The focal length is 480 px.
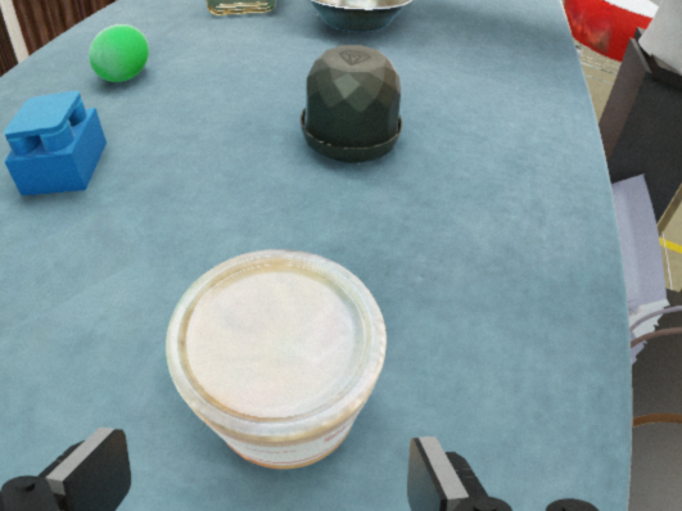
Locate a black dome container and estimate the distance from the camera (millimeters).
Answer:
(342, 111), 324 millimeters

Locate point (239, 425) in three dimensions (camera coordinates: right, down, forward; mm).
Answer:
(-35, 59, 155)

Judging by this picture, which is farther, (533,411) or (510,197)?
(510,197)

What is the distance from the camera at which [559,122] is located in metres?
0.420

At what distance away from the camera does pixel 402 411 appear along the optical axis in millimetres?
233

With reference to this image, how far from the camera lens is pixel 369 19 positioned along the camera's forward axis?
49.7 centimetres

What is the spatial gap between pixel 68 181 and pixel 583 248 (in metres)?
0.388

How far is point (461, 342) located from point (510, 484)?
85 mm

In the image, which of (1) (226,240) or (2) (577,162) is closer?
(1) (226,240)

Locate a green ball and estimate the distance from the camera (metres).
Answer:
[121,43], 0.404 metres

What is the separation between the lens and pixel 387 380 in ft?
0.800

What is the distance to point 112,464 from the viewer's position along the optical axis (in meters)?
0.115

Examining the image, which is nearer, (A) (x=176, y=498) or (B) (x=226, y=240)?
(A) (x=176, y=498)

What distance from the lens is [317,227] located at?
31.4 cm

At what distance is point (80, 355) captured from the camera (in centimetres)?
24.1

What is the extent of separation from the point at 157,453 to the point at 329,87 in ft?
0.837

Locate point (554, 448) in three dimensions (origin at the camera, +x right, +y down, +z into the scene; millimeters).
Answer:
(112, 101, 218)

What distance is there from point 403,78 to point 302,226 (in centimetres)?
22.9

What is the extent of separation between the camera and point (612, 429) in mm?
224

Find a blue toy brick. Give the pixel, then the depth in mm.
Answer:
(53,148), 302 mm
